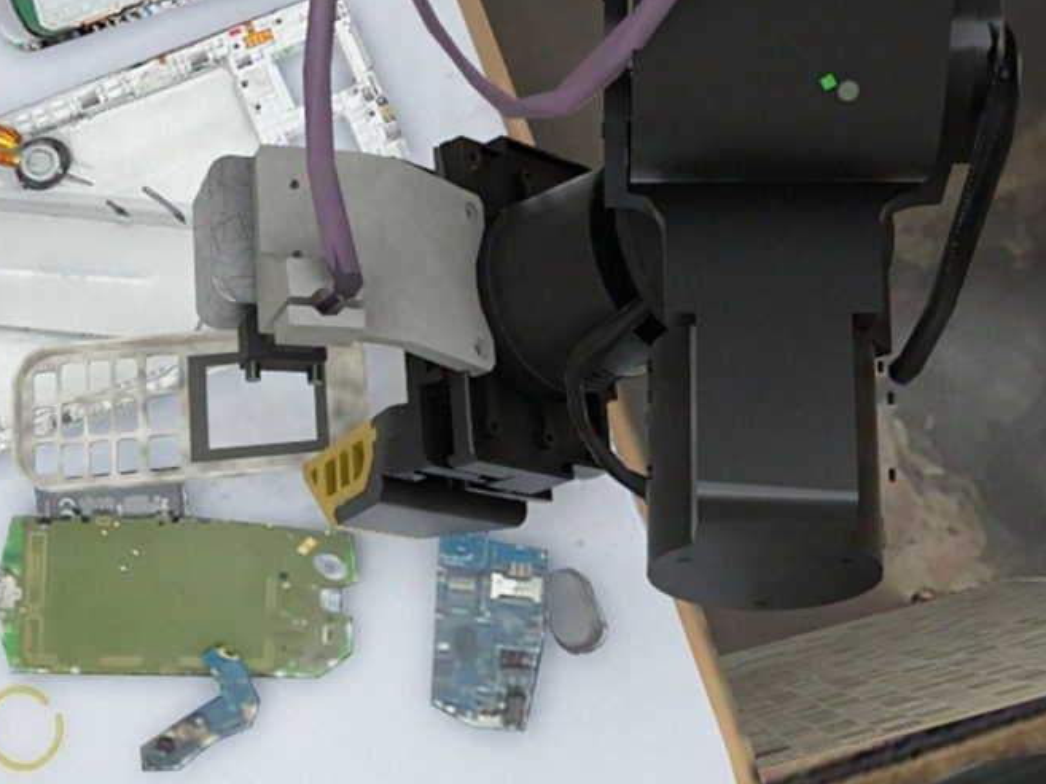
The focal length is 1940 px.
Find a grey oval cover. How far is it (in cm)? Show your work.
Location: (567, 603)
Edge pixels: (554, 570), (590, 653)
Apparent span = sqrt((590 - 554)^2 + (653 - 570)^2) = 90 px
Physical span ≈ 3.1 cm
Depth = focal length * physical span / apparent span = 1940 * 3.1 / 90 = 66.8 cm
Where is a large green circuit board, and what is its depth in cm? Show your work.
Location: (217, 585)
Edge pixels: (172, 675), (175, 514)
Apparent span = sqrt((175 - 172)^2 + (675 - 514)^2) = 161 px
Physical span ≈ 5.6 cm
Depth = focal length * physical span / apparent span = 1940 * 5.6 / 161 = 67.5 cm
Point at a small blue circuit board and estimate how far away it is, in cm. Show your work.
Location: (167, 749)
Edge pixels: (171, 771), (243, 669)
Apparent span = sqrt((243 - 171)^2 + (771 - 669)^2) = 125 px
Physical span ≈ 4.2 cm
Depth = focal length * physical span / apparent span = 1940 * 4.2 / 125 = 65.2 cm
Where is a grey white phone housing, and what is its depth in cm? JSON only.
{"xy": [0, 204], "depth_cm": 70.6}
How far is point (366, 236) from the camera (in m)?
0.51
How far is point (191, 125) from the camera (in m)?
0.71
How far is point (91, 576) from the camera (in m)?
0.67
